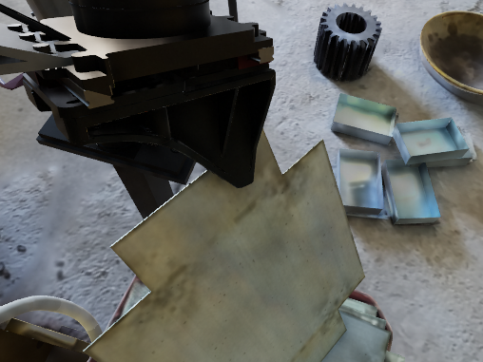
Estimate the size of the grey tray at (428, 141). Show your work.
True size ≈ 20.3 cm
Edge pixels: (396, 144), (461, 135)
Apparent size = sqrt((461 - 396)^2 + (144 - 135)^2) = 66 px
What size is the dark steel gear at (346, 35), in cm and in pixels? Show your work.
True size ≈ 22.7 cm
Edge pixels: (334, 74), (356, 7)
Apparent size = sqrt((356 - 334)^2 + (74 - 7)^2) = 71 px
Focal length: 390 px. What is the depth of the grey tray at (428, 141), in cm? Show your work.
Depth = focal length * true size / apparent size = 390 * 20.3 / 66 = 120.0 cm
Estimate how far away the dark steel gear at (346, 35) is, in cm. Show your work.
Depth = focal length * true size / apparent size = 390 * 22.7 / 71 = 124.7 cm
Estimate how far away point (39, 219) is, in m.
1.015
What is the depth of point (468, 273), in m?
1.057
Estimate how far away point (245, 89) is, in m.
0.212
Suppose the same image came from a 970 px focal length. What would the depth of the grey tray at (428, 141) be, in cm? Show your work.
Depth = focal length * true size / apparent size = 970 * 20.3 / 66 = 298.3 cm
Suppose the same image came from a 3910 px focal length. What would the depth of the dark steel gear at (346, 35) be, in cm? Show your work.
Depth = focal length * true size / apparent size = 3910 * 22.7 / 71 = 1250.1 cm
